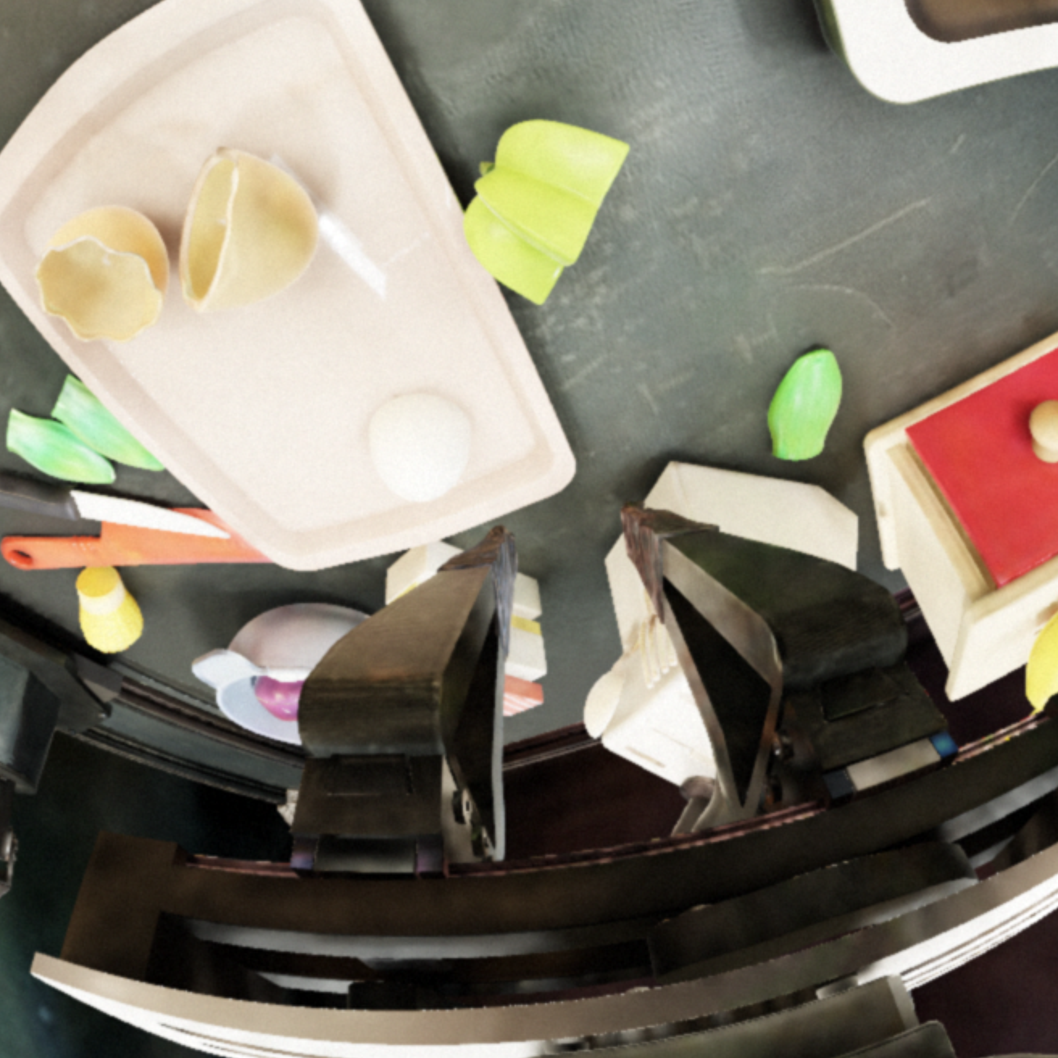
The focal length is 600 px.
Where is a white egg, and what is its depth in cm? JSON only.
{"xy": [412, 431], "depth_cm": 20.0}
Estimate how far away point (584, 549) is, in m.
0.30
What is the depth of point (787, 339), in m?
0.22
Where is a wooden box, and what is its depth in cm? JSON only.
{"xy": [1005, 474], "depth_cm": 21.6}
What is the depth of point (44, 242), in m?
0.13
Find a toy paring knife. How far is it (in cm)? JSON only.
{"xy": [29, 500], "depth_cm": 19.6}
